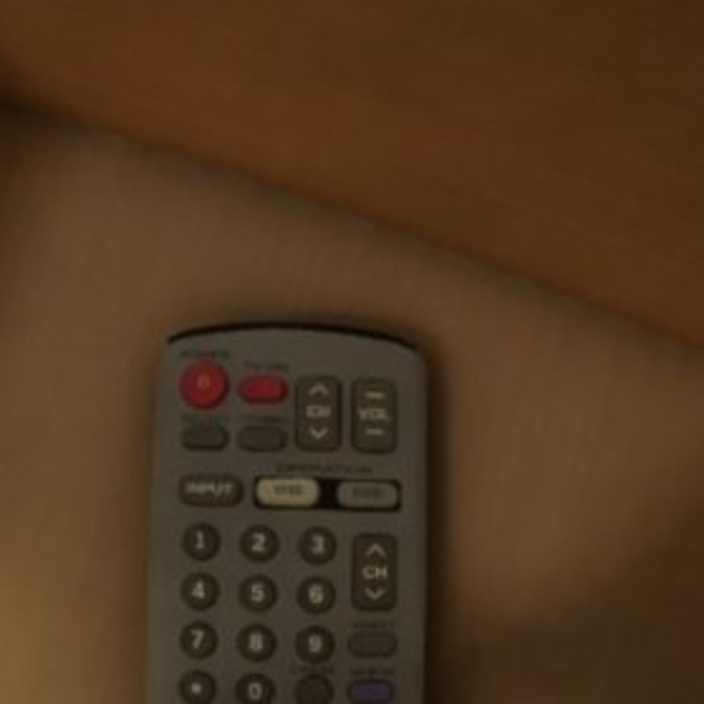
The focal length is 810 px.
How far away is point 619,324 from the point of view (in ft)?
0.576

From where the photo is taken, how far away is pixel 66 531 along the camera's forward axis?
6.23 inches

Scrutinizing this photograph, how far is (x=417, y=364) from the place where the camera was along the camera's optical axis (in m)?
0.156

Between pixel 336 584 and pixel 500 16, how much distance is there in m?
0.100

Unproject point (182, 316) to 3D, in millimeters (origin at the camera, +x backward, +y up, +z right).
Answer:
(-166, 7, -35)

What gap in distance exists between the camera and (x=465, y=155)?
0.128 meters

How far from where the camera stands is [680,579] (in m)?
0.170

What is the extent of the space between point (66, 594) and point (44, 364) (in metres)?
0.049

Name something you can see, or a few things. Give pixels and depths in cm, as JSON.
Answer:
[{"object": "remote control", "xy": [246, 483], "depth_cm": 14.6}]

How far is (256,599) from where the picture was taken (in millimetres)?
140

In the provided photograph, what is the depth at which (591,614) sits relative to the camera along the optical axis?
0.167 meters

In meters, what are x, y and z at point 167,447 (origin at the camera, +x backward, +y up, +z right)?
(-0.147, -0.018, -0.034)

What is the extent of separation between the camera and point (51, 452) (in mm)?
160
